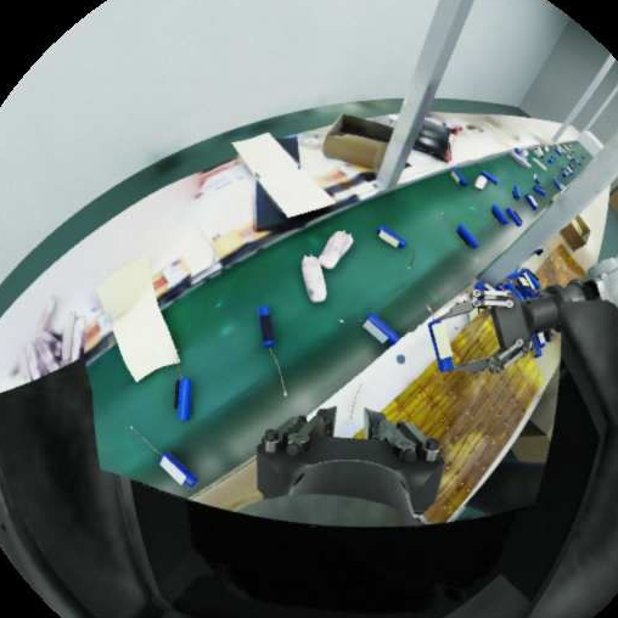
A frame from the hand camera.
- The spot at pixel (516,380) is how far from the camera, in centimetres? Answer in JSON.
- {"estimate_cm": 40.9}
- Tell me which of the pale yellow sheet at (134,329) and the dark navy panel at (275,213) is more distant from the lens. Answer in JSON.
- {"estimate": "dark navy panel"}
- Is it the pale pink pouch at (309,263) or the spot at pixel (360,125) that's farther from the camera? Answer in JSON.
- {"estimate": "spot at pixel (360,125)"}
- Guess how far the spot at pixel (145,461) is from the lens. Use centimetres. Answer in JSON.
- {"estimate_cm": 34.5}
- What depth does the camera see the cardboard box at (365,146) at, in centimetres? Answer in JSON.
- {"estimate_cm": 58.1}
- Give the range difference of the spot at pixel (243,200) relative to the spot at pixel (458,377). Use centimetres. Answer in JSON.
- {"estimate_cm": 14.0}
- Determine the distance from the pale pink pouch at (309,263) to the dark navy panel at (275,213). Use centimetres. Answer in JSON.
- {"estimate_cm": 13.0}
